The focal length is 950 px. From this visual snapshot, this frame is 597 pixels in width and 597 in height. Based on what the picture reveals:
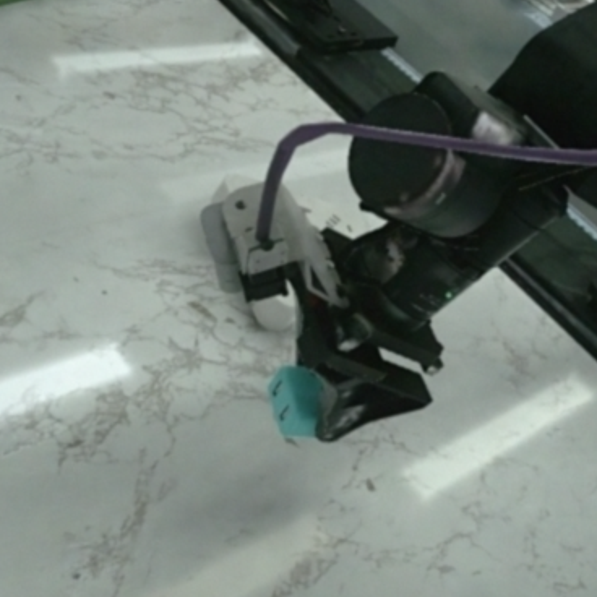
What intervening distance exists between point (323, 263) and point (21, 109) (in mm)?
450

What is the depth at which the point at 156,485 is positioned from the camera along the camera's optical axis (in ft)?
1.970

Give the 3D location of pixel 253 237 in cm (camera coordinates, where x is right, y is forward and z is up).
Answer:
(-2.1, 44.7, 2.9)

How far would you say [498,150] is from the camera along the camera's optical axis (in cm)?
33.7

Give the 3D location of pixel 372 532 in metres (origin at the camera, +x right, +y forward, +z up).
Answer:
(0.048, 0.620, -0.150)

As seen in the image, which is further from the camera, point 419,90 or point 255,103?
point 255,103

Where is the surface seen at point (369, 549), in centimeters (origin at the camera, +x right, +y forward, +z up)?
(4.5, 61.1, -15.8)

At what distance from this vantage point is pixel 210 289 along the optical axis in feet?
2.436

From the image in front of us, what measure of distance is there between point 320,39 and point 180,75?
7.32 inches

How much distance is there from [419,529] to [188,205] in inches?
13.34

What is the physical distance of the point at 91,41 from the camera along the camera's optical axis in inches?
37.70

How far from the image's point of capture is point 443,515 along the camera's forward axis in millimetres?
647

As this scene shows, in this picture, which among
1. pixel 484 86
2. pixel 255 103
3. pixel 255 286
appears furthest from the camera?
pixel 484 86

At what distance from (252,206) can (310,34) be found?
2.098 feet

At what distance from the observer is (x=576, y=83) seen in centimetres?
45.2

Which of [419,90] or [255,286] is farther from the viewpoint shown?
[255,286]

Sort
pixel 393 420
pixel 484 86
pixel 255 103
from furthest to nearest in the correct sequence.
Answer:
1. pixel 484 86
2. pixel 255 103
3. pixel 393 420

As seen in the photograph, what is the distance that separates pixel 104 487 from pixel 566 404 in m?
0.378

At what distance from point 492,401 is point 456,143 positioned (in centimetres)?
43.4

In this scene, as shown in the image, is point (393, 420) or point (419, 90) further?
point (393, 420)

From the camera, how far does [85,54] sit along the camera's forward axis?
93.6cm

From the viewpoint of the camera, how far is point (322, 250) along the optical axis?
1.696 ft

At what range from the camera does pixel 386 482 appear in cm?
65.4
